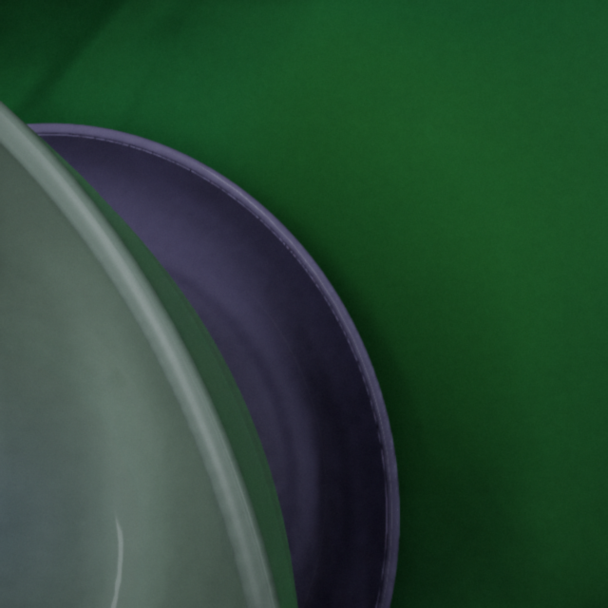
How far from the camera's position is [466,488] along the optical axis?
0.190 meters

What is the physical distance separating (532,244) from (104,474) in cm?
12.6

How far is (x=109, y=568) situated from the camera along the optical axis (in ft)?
0.544

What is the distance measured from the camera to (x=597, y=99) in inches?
7.33

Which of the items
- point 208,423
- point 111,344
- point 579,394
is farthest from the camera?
point 579,394

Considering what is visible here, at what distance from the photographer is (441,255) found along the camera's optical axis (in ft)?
0.635

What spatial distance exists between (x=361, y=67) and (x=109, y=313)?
10.4cm

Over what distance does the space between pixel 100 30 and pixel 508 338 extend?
156 mm

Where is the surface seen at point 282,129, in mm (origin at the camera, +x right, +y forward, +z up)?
(-6, 205, 52)

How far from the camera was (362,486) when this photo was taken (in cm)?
18.0

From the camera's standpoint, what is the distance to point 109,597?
0.165 meters

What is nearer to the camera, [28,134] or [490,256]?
[28,134]

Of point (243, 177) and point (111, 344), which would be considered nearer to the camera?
point (111, 344)

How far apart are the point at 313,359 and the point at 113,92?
105 mm

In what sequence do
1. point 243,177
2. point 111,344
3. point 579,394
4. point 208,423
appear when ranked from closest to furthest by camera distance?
1. point 208,423
2. point 111,344
3. point 579,394
4. point 243,177

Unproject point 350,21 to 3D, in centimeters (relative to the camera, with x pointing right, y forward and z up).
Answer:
(1.3, 20.1, 8.2)

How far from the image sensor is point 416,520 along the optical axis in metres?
0.192

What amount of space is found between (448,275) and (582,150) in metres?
0.049

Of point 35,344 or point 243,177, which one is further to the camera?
point 243,177

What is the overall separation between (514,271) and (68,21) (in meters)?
0.157

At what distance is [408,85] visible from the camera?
197mm

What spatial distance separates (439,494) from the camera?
0.628 feet

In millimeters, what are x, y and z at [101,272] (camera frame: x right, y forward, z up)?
(-42, 142, 7)
